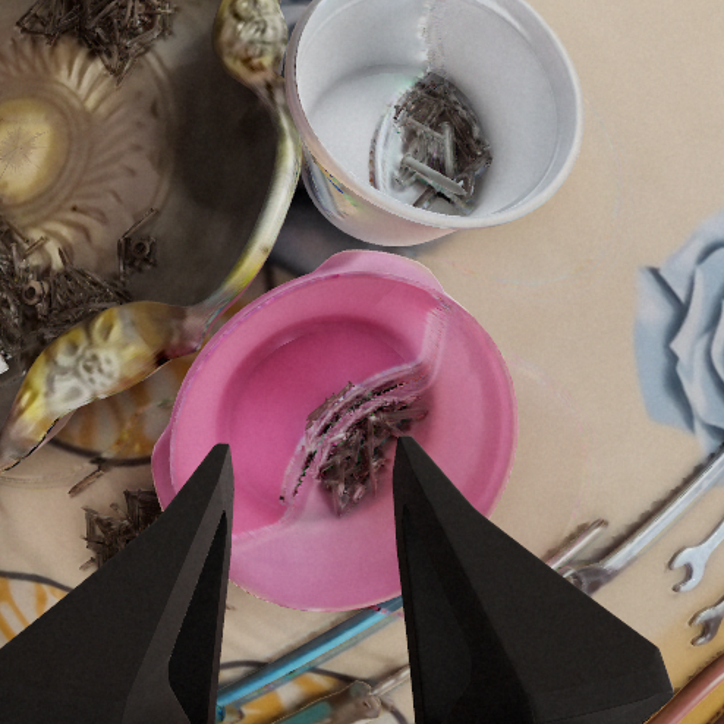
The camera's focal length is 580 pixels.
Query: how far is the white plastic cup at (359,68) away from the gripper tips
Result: Approx. 21.2 centimeters.
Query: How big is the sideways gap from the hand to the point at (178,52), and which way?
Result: 6.6 centimeters left.
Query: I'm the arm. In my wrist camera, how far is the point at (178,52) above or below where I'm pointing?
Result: 6.3 centimeters up.
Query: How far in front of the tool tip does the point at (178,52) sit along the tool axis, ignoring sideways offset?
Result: Approx. 20.9 centimeters.
